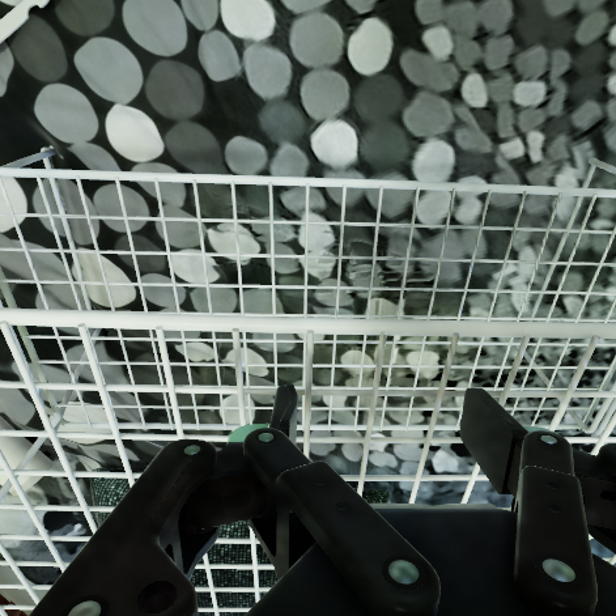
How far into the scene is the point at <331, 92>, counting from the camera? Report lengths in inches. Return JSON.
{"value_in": 16.8}
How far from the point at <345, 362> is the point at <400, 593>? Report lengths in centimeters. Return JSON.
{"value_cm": 53.6}
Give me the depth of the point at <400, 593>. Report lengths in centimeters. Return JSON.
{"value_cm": 6.1}
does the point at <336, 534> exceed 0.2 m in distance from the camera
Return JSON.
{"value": false}
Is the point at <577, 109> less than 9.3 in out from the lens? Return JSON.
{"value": false}
